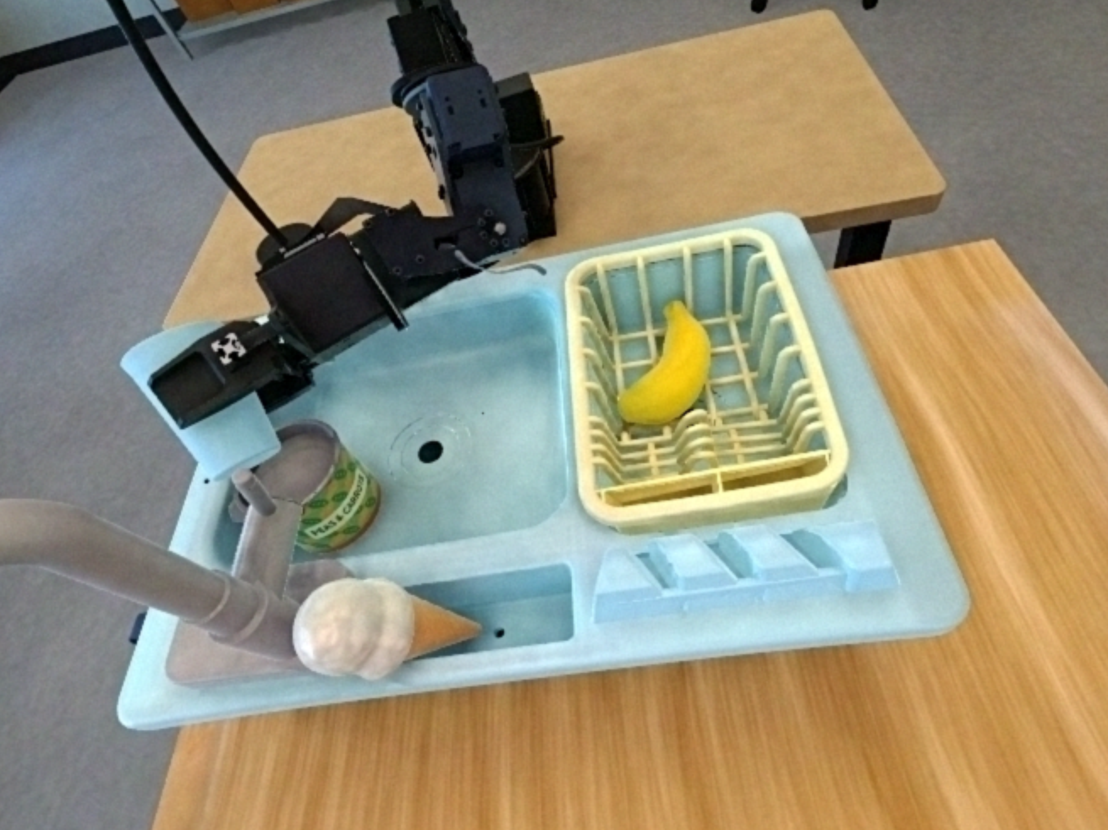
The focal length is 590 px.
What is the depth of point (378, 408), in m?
0.433
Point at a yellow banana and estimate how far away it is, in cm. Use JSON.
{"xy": [685, 384], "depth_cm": 34.4}
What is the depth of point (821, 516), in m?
0.267
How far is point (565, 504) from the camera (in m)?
0.297
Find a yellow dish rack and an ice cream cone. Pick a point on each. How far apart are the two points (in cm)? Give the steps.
Yellow dish rack: pixel (802, 491), depth ≈ 26.7 cm
Ice cream cone: pixel (379, 617), depth ≈ 24.3 cm
Offset across the image ≈ 19.1 cm
Depth offset = 26.7 − 24.3 = 2.4 cm
Total distance = √(offset across the image² + depth offset²) = √(19.1² + 2.4²) = 19.3 cm
